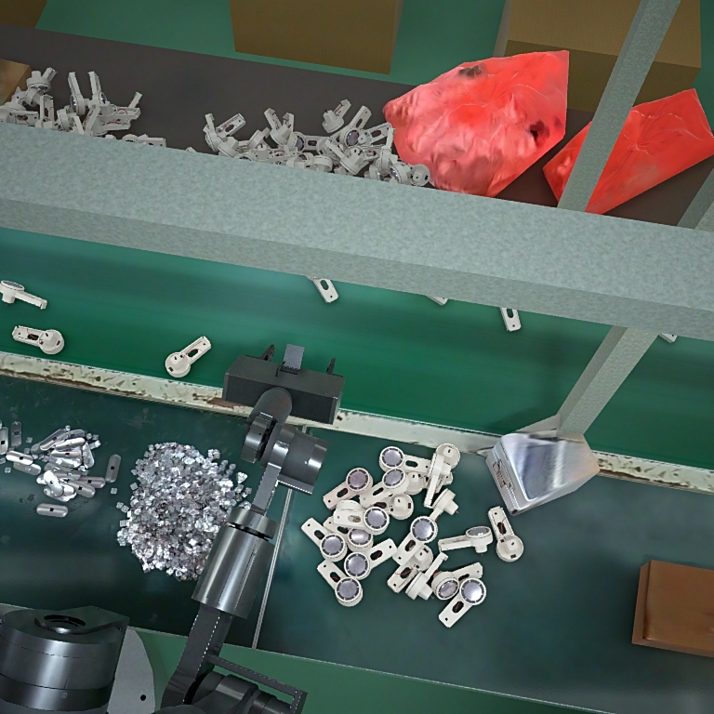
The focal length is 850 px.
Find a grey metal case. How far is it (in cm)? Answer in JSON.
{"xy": [528, 462], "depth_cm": 136.1}
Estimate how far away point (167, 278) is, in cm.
167.9
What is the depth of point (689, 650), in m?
1.371
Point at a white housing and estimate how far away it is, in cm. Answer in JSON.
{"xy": [181, 366], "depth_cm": 157.5}
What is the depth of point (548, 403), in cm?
158.7
